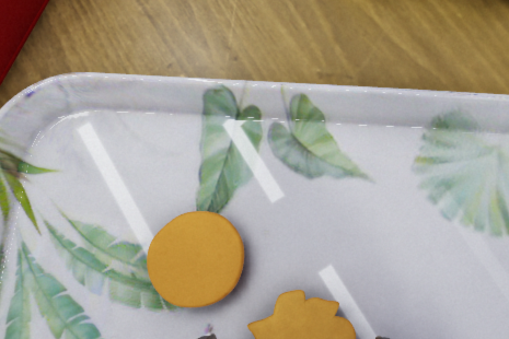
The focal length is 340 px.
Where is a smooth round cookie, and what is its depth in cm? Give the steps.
Position in the image: (187, 244)
Endpoints: (146, 259), (243, 259)
Size in the image = 243 - 146 = 97 px
Real size: about 4.3 cm
Depth = focal length * real size / size in the image = 340 * 4.3 / 97 = 15.1 cm
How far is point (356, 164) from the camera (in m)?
0.16
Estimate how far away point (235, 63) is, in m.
0.18
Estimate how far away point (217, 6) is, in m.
0.19
